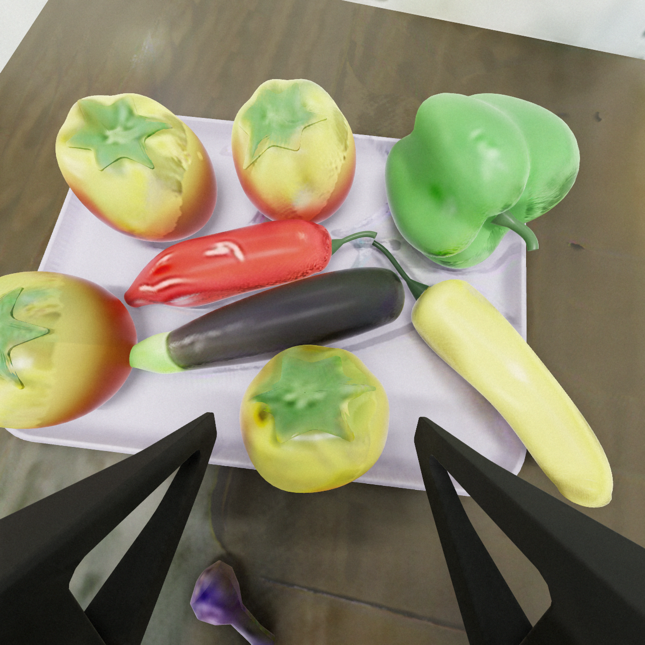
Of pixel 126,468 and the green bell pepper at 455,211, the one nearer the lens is pixel 126,468.
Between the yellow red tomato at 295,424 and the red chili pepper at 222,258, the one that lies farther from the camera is the red chili pepper.
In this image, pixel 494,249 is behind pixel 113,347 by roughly 25 mm.
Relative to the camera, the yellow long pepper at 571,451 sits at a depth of 108 mm.
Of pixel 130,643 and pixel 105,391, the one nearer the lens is pixel 130,643.
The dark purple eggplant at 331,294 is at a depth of 123 mm.
